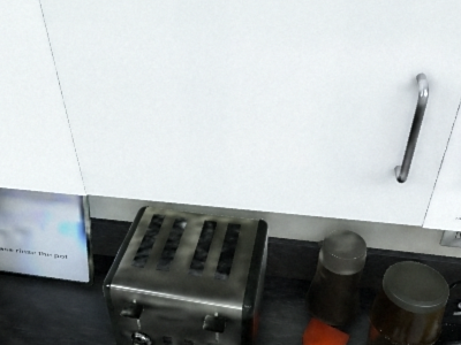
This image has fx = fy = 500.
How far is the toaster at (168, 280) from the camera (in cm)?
88.1
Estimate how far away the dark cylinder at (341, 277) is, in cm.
92.2
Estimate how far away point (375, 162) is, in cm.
51.2
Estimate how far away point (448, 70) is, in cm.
43.9
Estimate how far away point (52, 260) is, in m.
1.104
